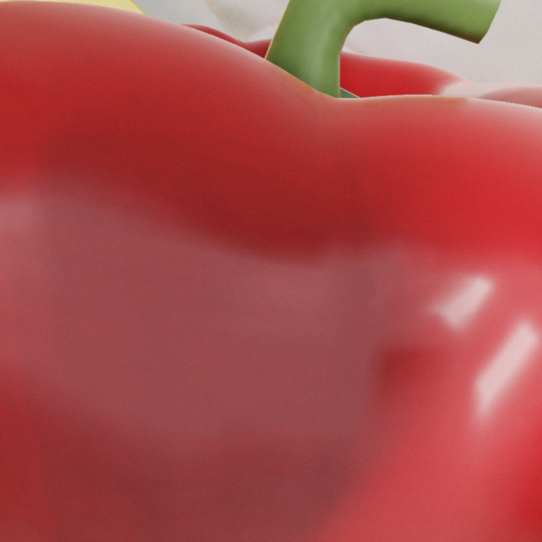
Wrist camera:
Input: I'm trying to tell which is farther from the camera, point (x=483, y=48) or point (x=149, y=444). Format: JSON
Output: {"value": "point (x=483, y=48)"}
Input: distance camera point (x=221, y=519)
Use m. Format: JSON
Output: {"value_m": 0.022}
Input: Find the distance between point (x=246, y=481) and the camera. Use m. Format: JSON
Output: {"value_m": 0.022}
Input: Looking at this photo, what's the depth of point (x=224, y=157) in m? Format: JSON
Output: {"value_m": 0.021}
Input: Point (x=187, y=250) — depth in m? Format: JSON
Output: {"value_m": 0.020}
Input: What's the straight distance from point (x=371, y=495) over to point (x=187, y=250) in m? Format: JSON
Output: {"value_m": 0.013}
